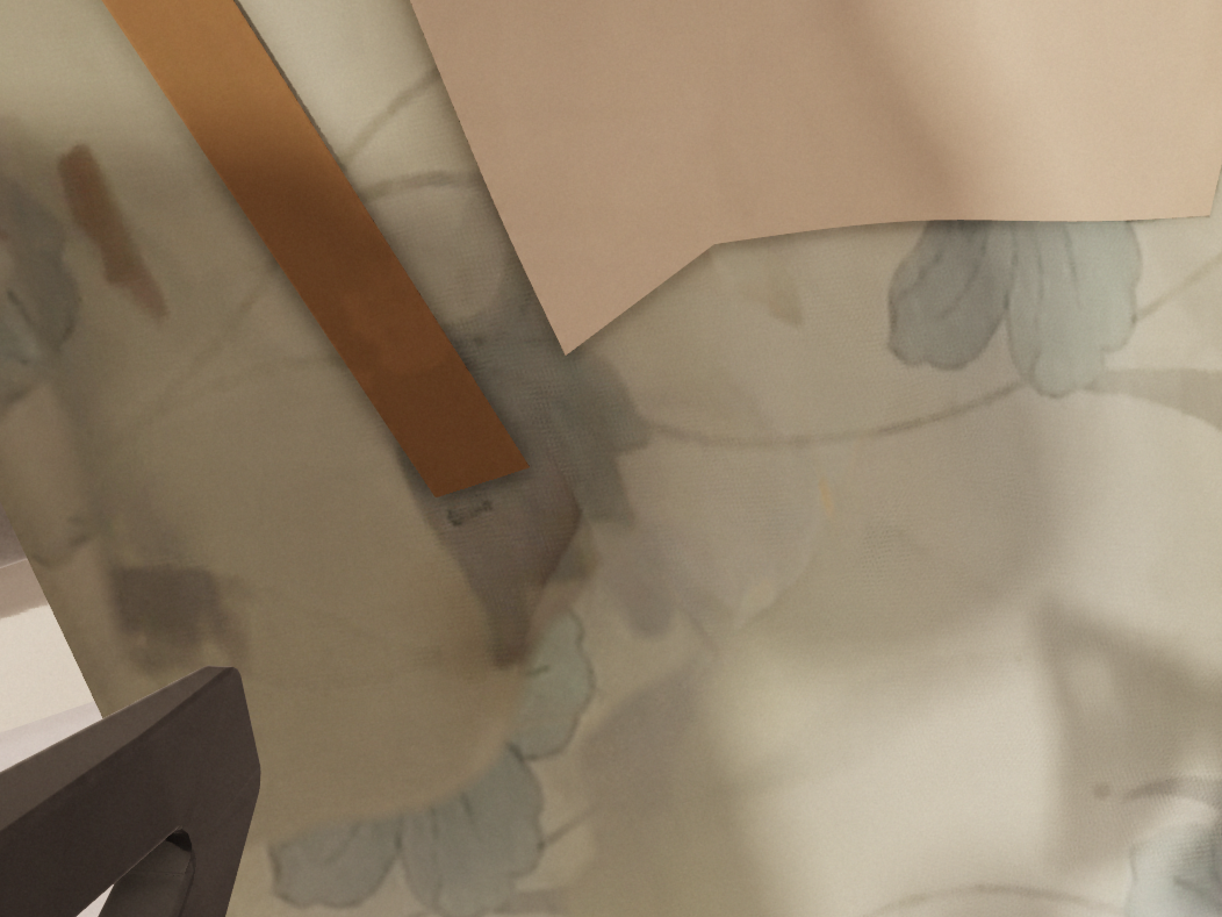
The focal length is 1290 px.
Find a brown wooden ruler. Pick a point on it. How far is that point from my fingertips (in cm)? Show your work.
Where the fingertips would meet: at (739, 743), depth ≈ 11.7 cm
Brown wooden ruler: at (430, 408), depth ≈ 32.3 cm
Ahead = object depth - fingertip depth = 32.3 - 11.7 = 20.6 cm
Right of the fingertips ≈ -7.0 cm
Down from the fingertips ≈ -4.8 cm
Total distance = √(ahead² + right² + down²) = √(20.6² + (-7.0)² + (-4.8)²) = 22.3 cm
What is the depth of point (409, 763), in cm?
34.9
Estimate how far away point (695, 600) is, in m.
0.355
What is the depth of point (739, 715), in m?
0.367
